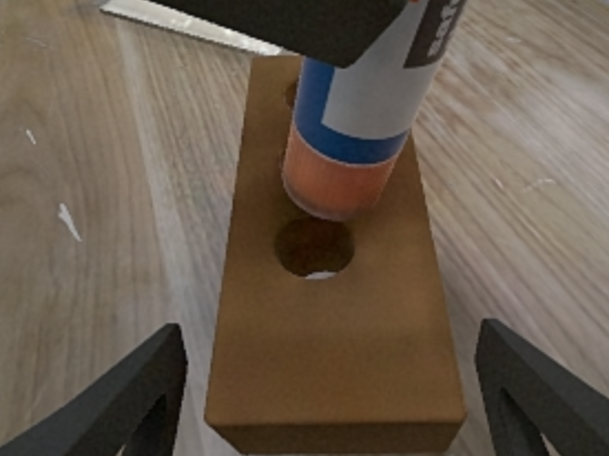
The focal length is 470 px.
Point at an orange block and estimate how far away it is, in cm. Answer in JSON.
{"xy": [348, 381], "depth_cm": 9.2}
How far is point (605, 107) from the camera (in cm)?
27.6
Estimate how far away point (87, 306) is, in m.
0.20
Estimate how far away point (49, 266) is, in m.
0.22
